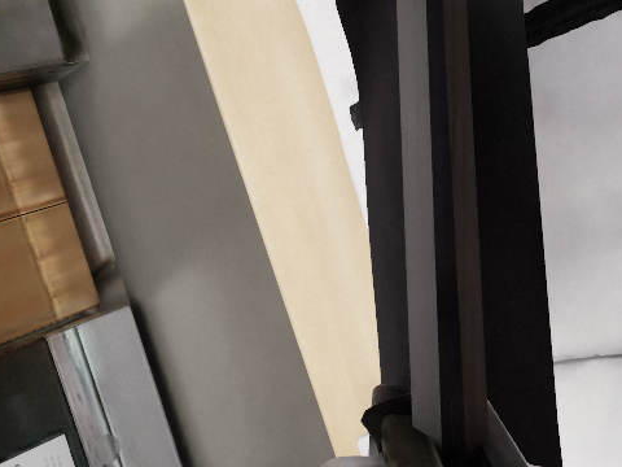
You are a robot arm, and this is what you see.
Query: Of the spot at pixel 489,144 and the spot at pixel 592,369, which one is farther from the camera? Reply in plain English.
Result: Depth comparison of the spot at pixel 592,369 and the spot at pixel 489,144: the farther is the spot at pixel 592,369.
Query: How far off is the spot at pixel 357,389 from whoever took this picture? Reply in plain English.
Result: The spot at pixel 357,389 appears at a camera distance of 46.5 centimeters.
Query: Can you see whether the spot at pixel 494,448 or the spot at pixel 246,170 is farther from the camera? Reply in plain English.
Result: Of the spot at pixel 494,448 and the spot at pixel 246,170, the camera is farther from the spot at pixel 246,170.
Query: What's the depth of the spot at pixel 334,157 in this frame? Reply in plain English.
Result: Seen from the camera, the spot at pixel 334,157 lies at a depth of 42.3 centimeters.
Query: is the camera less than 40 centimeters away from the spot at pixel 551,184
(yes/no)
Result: Yes
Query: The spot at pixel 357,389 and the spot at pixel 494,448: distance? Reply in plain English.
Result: Measured in 3D, the distance from the spot at pixel 357,389 to the spot at pixel 494,448 is 33.0 centimeters.
